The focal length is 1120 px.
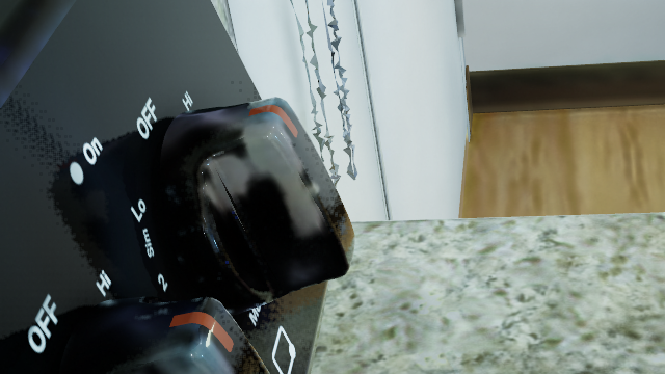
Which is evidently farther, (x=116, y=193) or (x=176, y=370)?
(x=116, y=193)

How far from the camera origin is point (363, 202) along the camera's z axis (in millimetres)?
1115

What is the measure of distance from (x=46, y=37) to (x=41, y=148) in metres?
0.027

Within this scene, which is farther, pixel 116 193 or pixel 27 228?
pixel 116 193

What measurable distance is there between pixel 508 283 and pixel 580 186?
1.518 m

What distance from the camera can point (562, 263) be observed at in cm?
67.4

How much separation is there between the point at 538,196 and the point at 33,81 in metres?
1.953

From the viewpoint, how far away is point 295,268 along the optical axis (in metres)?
0.284

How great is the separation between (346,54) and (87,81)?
0.814 m

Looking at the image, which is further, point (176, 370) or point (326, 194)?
point (326, 194)

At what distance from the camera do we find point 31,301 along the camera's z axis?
0.215 metres

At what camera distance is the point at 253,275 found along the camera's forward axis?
277mm

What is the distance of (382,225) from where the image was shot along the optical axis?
0.730m

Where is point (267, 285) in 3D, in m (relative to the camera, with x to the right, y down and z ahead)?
(-0.016, 0.025, 0.283)

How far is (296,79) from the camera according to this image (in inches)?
33.73

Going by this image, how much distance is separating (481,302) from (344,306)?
3.23 inches

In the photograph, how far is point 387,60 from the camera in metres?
1.279

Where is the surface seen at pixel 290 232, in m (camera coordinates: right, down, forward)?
(-0.010, 0.011, 0.278)

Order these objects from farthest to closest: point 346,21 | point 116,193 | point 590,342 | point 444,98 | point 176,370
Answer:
point 444,98, point 346,21, point 590,342, point 116,193, point 176,370

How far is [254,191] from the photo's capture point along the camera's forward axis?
0.890 feet

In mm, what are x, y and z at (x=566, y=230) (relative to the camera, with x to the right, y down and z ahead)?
(146, 27, 698)

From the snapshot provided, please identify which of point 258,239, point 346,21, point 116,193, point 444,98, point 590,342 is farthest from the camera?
point 444,98

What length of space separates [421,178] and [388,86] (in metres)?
0.287
